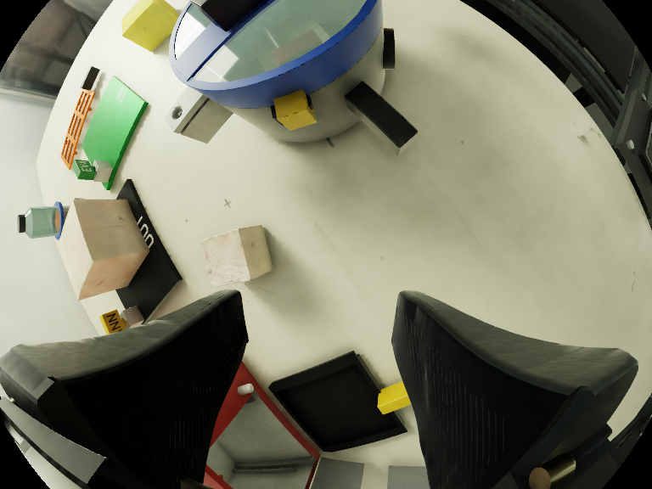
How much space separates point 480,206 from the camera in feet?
0.56

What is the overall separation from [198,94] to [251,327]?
20.0 cm

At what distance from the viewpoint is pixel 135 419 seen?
25mm

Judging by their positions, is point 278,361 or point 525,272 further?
point 278,361

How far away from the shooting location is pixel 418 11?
0.518 feet

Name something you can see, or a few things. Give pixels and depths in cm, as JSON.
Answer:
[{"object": "large pale wooden cube", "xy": [114, 255], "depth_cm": 19.0}, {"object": "pot", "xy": [353, 104], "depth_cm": 13.4}, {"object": "tray", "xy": [346, 401], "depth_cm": 21.2}, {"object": "small wooden cube", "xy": [235, 249], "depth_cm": 17.5}]

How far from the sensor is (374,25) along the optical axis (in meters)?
0.09

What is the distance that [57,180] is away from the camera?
31.5cm

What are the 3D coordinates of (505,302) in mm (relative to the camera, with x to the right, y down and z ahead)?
(152, 49, 175)

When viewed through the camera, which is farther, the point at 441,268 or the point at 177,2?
the point at 177,2

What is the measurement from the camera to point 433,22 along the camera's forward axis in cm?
15.7

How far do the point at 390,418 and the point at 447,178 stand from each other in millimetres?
226

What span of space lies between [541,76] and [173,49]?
301 millimetres

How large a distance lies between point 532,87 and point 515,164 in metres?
0.09

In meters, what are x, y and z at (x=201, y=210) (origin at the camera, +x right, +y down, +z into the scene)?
(-0.121, -0.033, 0.225)

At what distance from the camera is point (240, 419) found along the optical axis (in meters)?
0.23

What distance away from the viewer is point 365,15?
0.08 metres

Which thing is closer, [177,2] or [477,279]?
[477,279]
